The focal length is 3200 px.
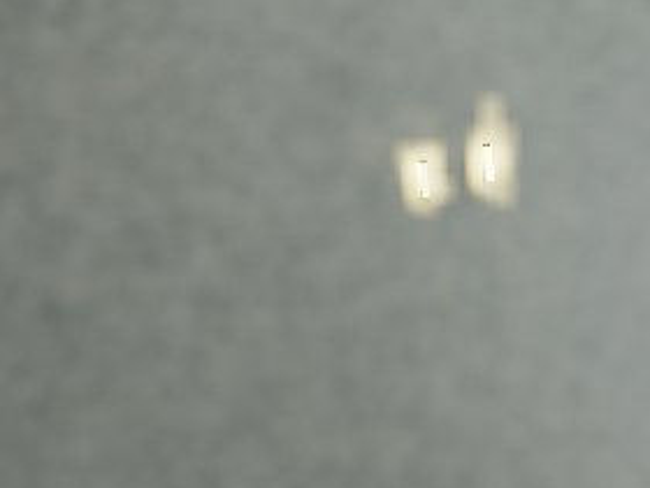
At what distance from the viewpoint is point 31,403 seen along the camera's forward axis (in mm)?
511

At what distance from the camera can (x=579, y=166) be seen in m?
0.546

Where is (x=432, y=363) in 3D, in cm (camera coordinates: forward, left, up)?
(54.5, -1.8, -2.0)

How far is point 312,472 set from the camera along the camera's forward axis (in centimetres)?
54.0

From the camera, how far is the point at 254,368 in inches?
20.80

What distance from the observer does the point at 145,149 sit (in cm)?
50.6

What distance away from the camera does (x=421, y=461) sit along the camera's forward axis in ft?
1.804

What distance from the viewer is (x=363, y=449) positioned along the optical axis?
1.783ft

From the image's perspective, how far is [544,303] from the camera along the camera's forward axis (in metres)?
0.552

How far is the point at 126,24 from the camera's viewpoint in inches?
19.60
